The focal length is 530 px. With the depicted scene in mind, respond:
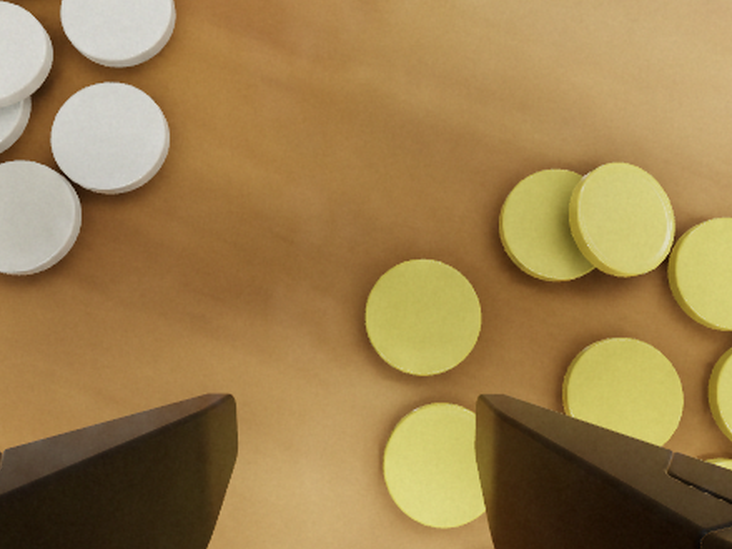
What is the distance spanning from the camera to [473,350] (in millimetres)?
132

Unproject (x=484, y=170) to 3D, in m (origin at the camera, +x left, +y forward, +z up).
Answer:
(-0.031, 0.139, 0.027)

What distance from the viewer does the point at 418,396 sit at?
0.130 meters

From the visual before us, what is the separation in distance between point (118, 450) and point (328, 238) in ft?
0.295

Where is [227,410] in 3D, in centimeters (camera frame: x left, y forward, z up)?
(2.0, 7.9, -2.0)

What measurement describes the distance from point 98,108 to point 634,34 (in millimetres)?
142

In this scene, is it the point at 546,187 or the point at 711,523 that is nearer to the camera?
the point at 711,523

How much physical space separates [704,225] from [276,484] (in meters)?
0.123

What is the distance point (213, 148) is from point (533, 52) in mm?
88

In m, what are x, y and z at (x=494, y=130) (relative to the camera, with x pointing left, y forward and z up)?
(-0.034, 0.141, 0.038)

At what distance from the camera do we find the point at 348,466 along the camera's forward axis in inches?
5.01

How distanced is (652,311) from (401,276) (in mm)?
64

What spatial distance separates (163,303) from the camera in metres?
0.135

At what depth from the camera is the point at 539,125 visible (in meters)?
0.141

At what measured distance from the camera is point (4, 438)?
13.0cm

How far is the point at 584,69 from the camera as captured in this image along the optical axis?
14.3 centimetres

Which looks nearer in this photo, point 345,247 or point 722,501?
point 722,501

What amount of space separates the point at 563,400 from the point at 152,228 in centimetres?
11.1

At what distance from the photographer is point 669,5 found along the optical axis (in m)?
0.146

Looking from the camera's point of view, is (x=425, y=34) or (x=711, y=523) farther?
(x=425, y=34)

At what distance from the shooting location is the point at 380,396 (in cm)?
13.0
